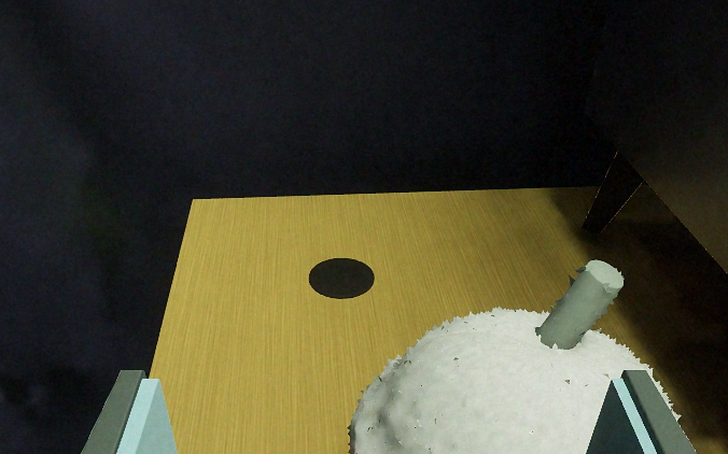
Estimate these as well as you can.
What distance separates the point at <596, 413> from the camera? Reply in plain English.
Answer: Close to 8.9 in.
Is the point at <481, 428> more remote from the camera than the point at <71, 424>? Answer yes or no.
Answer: No.
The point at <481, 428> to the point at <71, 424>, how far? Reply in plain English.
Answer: Around 32.6 in.
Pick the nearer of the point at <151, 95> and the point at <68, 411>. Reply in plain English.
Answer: The point at <151, 95> is nearer the lens.
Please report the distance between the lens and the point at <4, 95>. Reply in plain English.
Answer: It's 26.9 in away.
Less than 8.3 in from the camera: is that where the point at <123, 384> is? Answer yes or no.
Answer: Yes.
